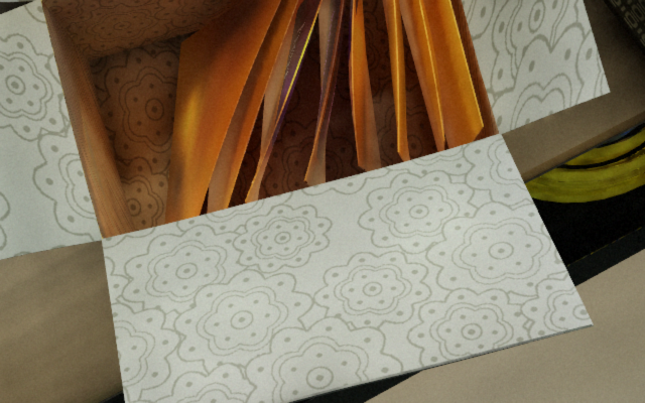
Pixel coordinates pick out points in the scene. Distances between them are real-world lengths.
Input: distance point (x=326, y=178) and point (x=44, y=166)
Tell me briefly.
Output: It comes to 10.8 centimetres.
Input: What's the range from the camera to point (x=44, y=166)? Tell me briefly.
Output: 35.0 centimetres or so.
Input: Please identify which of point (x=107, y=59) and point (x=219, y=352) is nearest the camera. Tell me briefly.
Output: Point (x=219, y=352), by the look of it.
